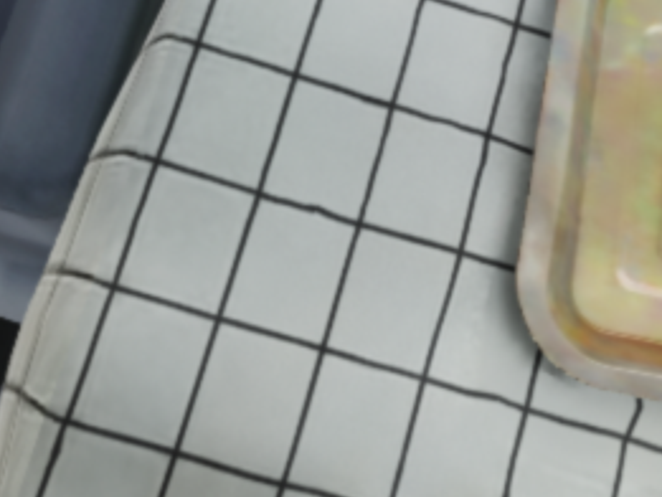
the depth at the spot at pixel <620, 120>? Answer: ~29.9 cm.
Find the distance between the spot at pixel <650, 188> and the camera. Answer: ~29.4 cm.
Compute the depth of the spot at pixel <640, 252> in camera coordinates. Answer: ~29.0 cm.
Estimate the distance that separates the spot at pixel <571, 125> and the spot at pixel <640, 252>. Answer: ~5.3 cm.
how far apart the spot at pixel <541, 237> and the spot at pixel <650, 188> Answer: ~5.4 cm.
